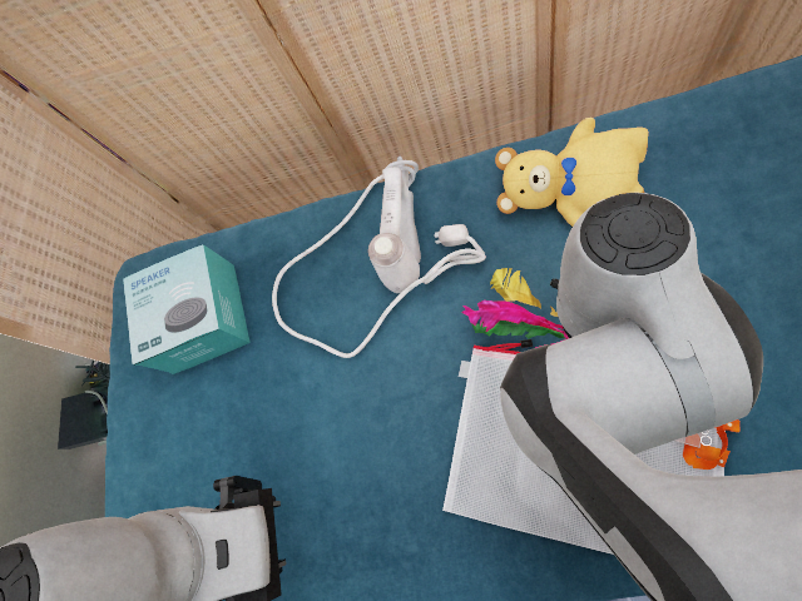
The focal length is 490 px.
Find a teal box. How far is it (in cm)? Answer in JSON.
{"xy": [183, 302], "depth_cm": 81.6}
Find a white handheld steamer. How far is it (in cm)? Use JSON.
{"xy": [401, 257], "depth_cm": 74.7}
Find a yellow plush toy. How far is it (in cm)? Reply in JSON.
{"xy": [584, 163], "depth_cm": 71.5}
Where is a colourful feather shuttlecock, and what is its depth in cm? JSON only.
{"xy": [491, 321], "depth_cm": 71.8}
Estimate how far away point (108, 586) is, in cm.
31.0
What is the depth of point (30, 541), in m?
0.301
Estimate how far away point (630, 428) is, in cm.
33.2
